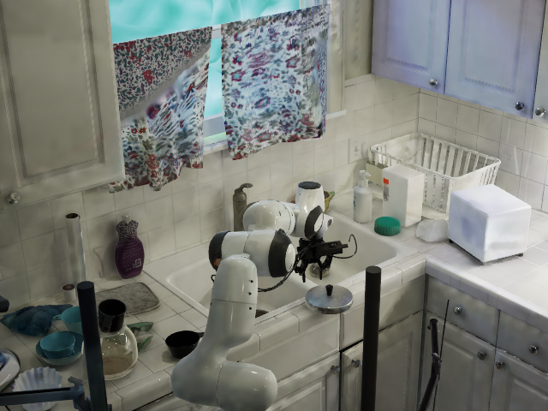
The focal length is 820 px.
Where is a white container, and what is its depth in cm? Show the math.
Location: (399, 202)
Endpoints: (403, 165), (403, 226)
Apparent span = 226 - 165 = 61 px
Actual span: about 23.6 cm
Distance = focal length * actual span / apparent span = 820 * 23.6 / 61 = 317.2 cm
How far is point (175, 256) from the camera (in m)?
2.965
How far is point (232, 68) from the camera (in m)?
2.850
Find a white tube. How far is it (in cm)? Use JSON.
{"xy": [75, 244], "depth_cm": 264.8}
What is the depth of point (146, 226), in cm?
287.8
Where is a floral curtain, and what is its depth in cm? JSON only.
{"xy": [255, 57], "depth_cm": 289.7}
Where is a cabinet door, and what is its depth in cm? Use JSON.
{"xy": [425, 43], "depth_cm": 306.9}
